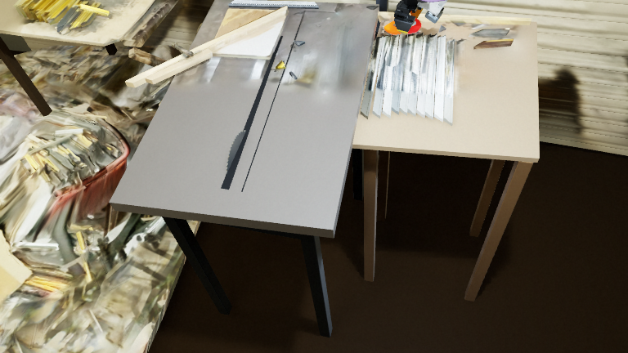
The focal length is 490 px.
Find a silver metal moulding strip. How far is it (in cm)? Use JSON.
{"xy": [297, 4], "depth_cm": 177.8}
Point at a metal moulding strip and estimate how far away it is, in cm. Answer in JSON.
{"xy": [373, 72], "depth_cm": 156.9}
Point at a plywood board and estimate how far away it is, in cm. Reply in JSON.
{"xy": [265, 33], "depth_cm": 167.9}
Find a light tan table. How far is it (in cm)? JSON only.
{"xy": [480, 91], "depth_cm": 149.2}
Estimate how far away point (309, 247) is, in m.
1.433
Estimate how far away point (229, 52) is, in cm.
163.0
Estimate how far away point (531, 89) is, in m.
1.480
